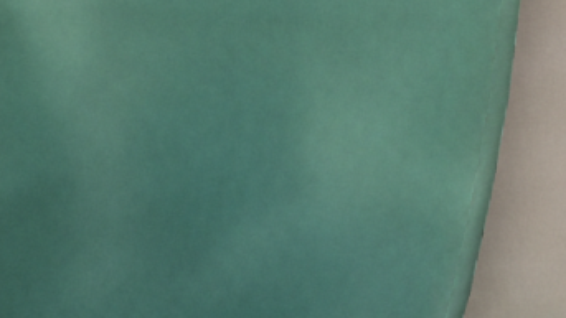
(1) Between the spot at pixel (403, 262) and the spot at pixel (22, 124), what's the distance?
1. 53 mm
2. 28 mm
Solution: 1
(2) What's the depth to the spot at pixel (22, 124)?
1. 1174 mm
2. 578 mm
3. 284 mm
4. 140 mm
Solution: 4
(3) Where along the depth axis is the spot at pixel (141, 271), counting from the camera?
1. 147 mm
2. 95 mm
3. 40 mm
4. 62 mm
Solution: 1
(4) Report the depth value at the spot at pixel (42, 183).
1. 143 mm
2. 69 mm
Solution: 1
(5) Compute the depth of the spot at pixel (28, 68) in camera coordinates.
1. 137 mm
2. 66 mm
Solution: 1
(6) What's the straight distance from the spot at pixel (66, 66) over to the spot at pixel (42, 183) in millimeters?
Solution: 16 mm
(7) Give the depth of the spot at pixel (311, 17) relative to the camera.
1. 203 mm
2. 138 mm
Solution: 2
(8) Calculate the distance from the spot at pixel (141, 271) to the spot at pixel (28, 68).
1. 31 mm
2. 15 mm
Solution: 1
